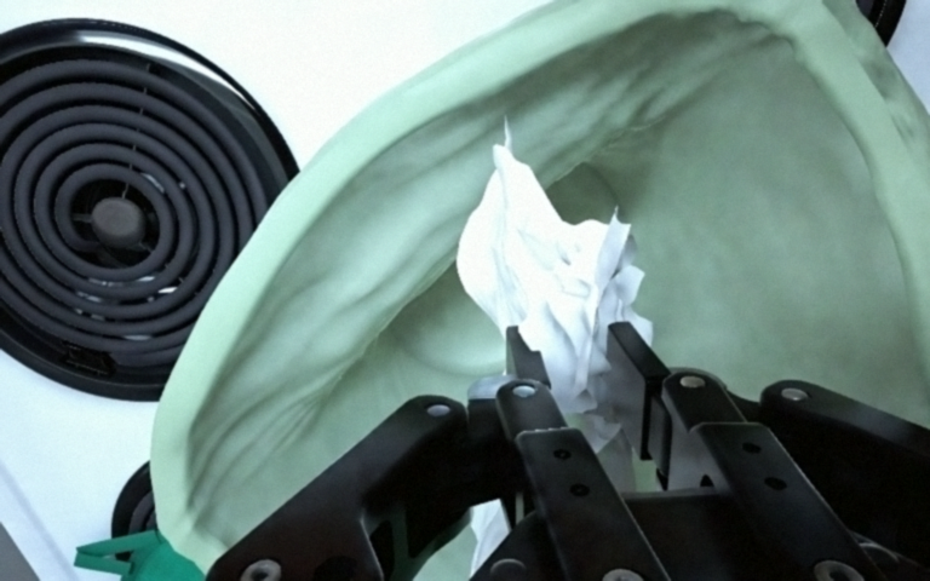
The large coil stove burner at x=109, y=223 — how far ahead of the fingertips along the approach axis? 21.5 centimeters
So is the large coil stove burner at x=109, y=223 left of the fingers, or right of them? left
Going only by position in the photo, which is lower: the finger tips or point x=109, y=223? the finger tips
